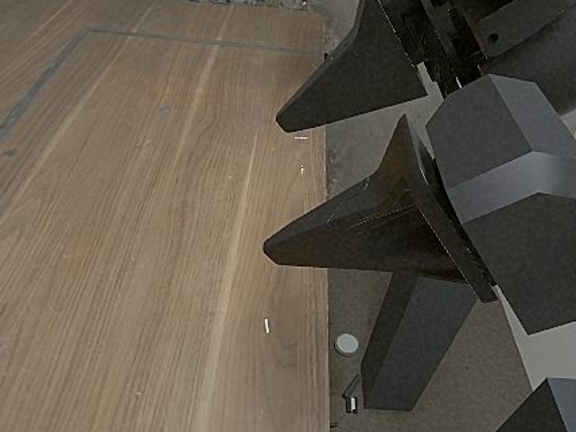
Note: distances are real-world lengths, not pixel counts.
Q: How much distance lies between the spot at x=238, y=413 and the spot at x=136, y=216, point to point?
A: Straight line: 29.0cm.
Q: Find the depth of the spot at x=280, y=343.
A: The depth is 47.7cm.
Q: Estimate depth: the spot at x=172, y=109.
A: Looks like 78.5cm.
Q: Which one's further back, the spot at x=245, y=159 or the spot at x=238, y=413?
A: The spot at x=245, y=159 is more distant.
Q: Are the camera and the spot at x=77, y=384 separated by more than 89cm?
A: No
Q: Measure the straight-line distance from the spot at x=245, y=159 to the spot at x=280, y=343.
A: Close to 31.4cm.
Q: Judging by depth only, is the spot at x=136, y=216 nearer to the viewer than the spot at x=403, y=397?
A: Yes
